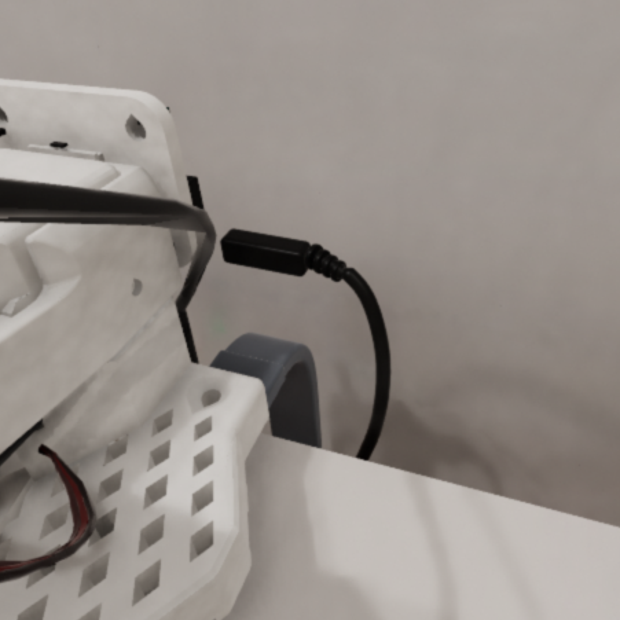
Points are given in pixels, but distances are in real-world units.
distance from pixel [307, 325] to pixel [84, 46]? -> 14.4 cm
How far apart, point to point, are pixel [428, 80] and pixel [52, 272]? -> 12.1 cm
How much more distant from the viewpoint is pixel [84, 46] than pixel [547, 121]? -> 4.5 cm
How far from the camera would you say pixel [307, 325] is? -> 25.0 cm
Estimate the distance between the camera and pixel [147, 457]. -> 12.2 cm
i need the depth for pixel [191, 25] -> 17.7 cm
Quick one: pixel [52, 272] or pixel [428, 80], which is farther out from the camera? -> Pixel [428, 80]
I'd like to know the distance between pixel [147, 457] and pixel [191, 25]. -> 14.0 cm
